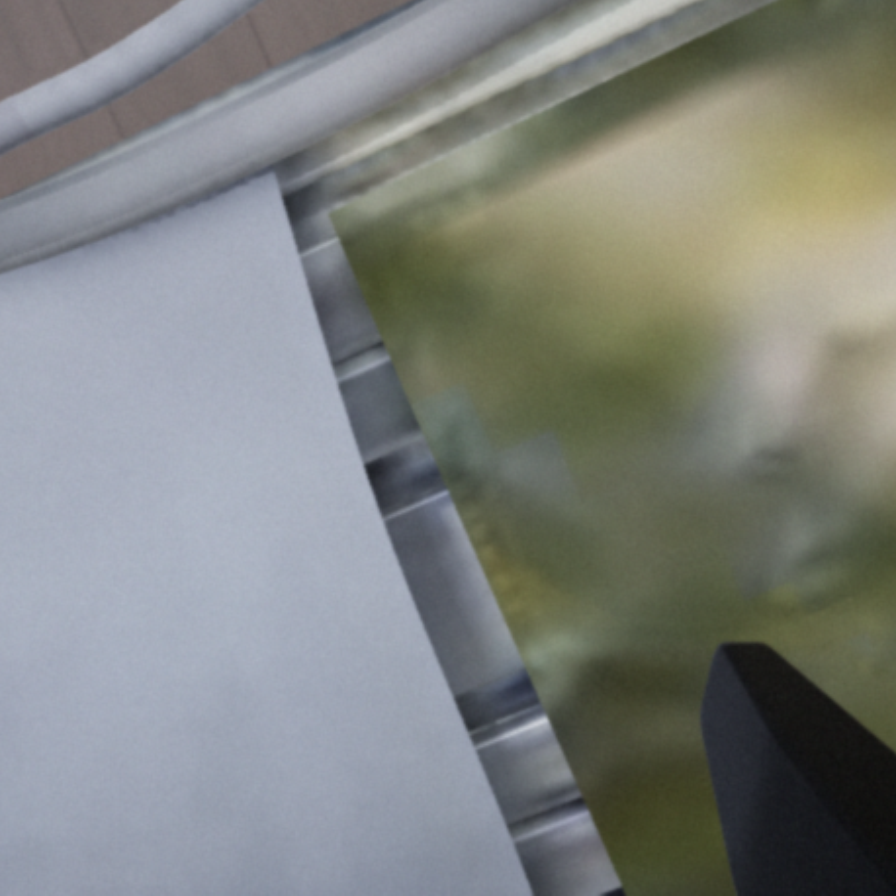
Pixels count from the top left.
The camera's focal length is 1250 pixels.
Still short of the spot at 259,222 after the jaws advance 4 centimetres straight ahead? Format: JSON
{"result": true}

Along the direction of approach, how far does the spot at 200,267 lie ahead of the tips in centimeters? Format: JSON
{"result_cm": 8.3}

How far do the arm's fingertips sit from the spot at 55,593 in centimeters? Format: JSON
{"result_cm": 9.1}

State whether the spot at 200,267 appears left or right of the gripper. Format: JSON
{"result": "left"}

